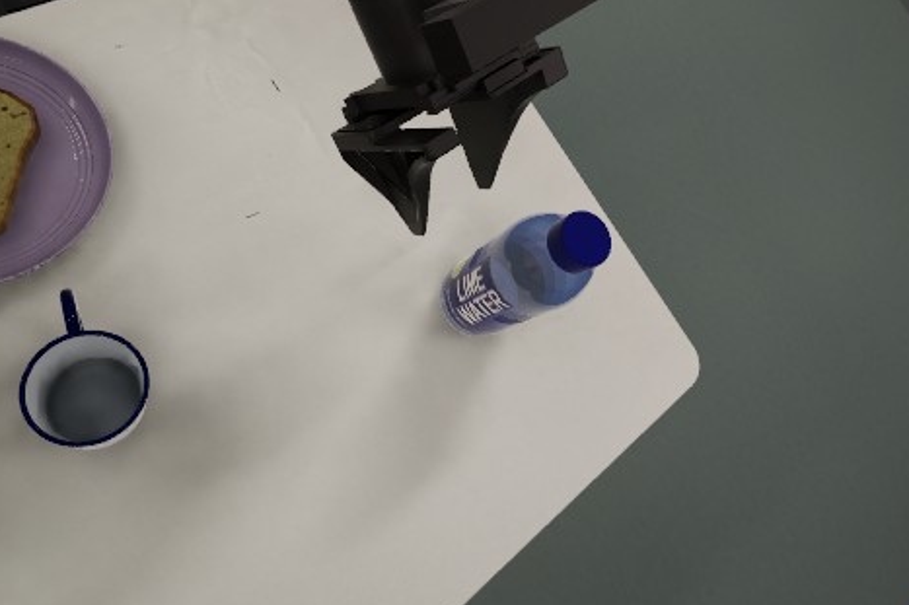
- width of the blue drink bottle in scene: 0.069m
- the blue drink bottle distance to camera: 0.521m
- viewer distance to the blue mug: 0.535m
